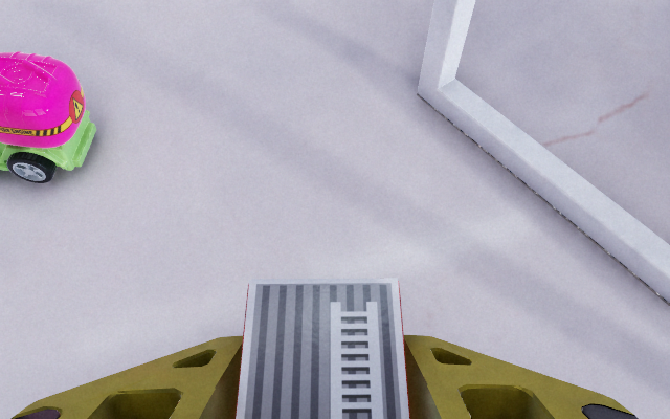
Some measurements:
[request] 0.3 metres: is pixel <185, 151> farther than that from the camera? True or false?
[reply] False.
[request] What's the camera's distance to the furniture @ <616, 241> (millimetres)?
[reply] 154
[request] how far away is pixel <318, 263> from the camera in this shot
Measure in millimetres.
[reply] 159
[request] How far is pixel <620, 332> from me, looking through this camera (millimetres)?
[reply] 147
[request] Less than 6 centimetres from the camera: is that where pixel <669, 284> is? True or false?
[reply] False.
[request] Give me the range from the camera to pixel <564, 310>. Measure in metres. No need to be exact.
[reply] 0.15
